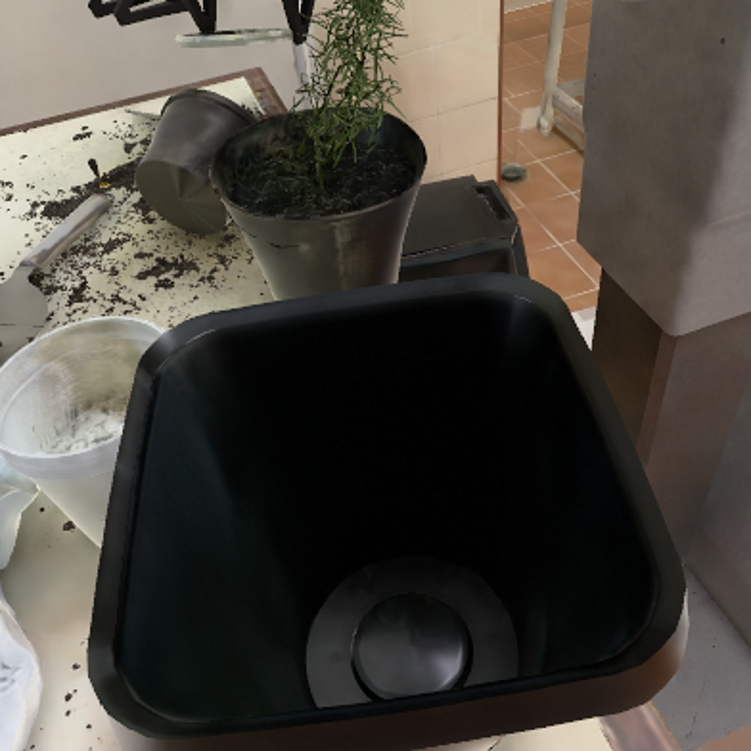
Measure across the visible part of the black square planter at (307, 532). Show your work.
True size: about 16.8 cm
Edge pixels: (99, 557), (653, 491)
Size in the image = sqrt((653 - 99)^2 + (557 - 491)^2) = 558 px
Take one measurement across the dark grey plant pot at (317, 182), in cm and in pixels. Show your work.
True size: about 13.0 cm
Edge pixels: (216, 152), (415, 133)
Size in the image = sqrt((415 - 216)^2 + (152 - 133)^2) = 200 px
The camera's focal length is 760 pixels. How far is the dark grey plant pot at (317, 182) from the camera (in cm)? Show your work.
Distance from the camera = focal length * true size / size in the image = 760 * 13.0 / 200 = 49.4 cm
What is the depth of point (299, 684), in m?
0.33
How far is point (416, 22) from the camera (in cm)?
152.4
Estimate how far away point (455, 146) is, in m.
1.75
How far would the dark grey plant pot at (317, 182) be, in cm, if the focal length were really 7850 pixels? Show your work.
Distance from the camera = focal length * true size / size in the image = 7850 * 13.0 / 200 = 510.2 cm
